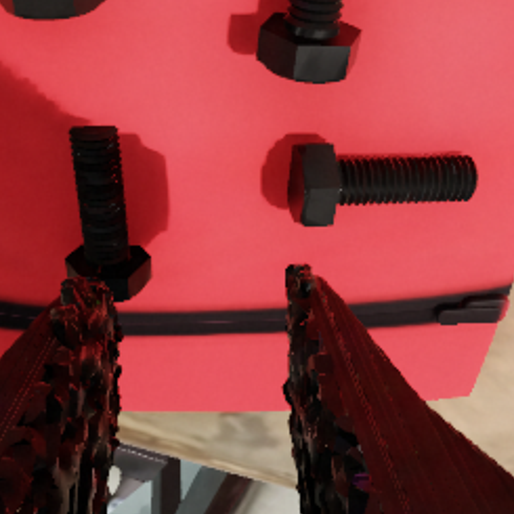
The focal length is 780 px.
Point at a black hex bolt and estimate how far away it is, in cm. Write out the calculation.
Position in the image: (311, 204)
Endpoints: (287, 184), (477, 184)
Size in the image = 477 − 287 = 190 px
Physical size ≈ 3.1 cm
Distance from the camera = focal length × physical size / size in the image = 780 × 3.1 / 190 = 12.7 cm
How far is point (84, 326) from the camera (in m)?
0.09
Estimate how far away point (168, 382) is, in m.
0.18
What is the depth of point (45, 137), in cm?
12.1
